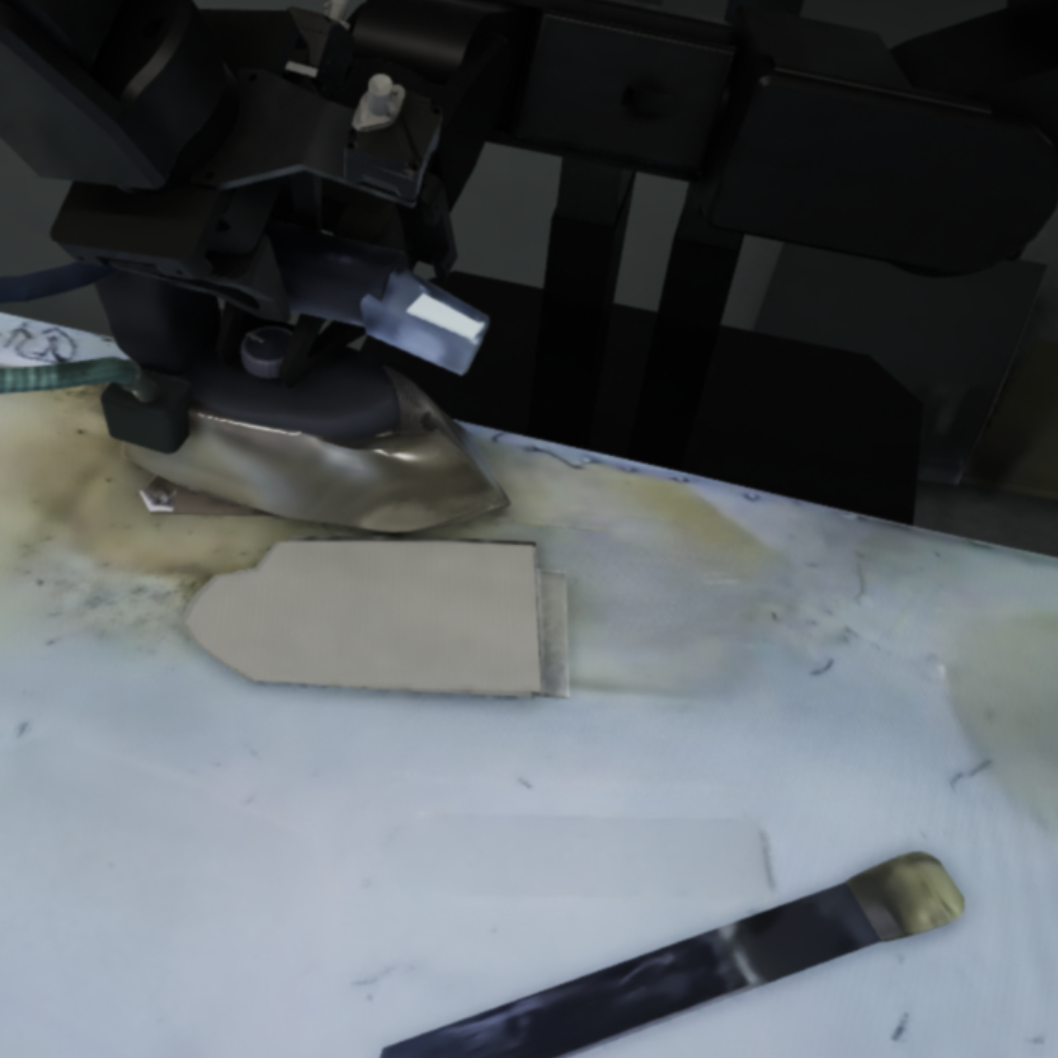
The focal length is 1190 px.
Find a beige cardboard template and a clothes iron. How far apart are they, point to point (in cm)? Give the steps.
Beige cardboard template: at (468, 625), depth ~ 51.1 cm
Clothes iron: at (405, 476), depth ~ 53.2 cm
Offset across the image ~ 7.0 cm
Depth offset = 53.2 - 51.1 = 2.1 cm
Distance = sqrt(offset across the image**2 + depth offset**2) = sqrt(7.0**2 + 2.1**2) = 7.3 cm
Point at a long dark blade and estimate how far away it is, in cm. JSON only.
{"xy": [624, 1002], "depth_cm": 41.4}
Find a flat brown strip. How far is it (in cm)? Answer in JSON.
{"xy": [171, 495], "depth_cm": 56.3}
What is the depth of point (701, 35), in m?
0.60
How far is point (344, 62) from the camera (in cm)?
48.2
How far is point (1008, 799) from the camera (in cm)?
46.3
